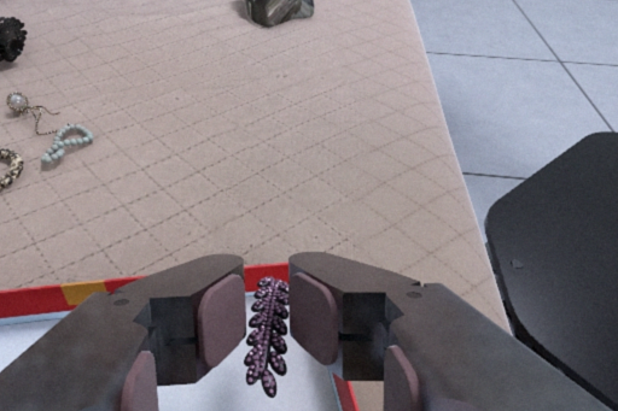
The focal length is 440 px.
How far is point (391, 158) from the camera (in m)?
0.392
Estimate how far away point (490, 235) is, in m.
0.513
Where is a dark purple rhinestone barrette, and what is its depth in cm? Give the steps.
Pixel: (255, 359)
Opposite edges: (247, 336), (282, 337)
Size in pixels = sqrt((282 - 247)**2 + (337 - 336)**2) = 35 px
Physical size ~ 1.5 cm
Distance = focal length * physical size / size in pixels = 440 * 1.5 / 35 = 18.9 cm
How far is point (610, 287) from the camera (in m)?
0.462
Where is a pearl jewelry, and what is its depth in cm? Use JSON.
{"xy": [16, 100], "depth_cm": 42.6}
